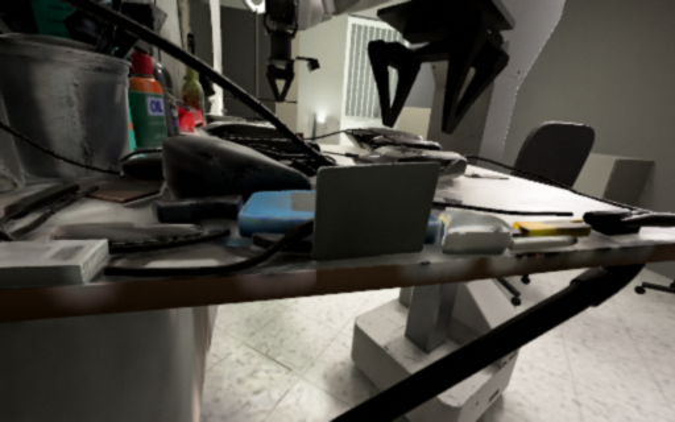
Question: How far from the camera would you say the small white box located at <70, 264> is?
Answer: 10.1 centimeters

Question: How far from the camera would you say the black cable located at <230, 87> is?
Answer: 9.9 centimeters

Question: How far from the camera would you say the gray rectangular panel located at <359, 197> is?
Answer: 12.6 centimeters

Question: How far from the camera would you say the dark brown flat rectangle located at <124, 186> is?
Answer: 21.1 centimeters

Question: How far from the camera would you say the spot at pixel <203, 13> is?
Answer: 124.4 centimeters

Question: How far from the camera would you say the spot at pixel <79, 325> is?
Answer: 35.2 centimeters

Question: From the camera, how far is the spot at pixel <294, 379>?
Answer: 122.8 centimeters

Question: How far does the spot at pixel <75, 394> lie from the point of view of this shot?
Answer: 34.3 centimeters

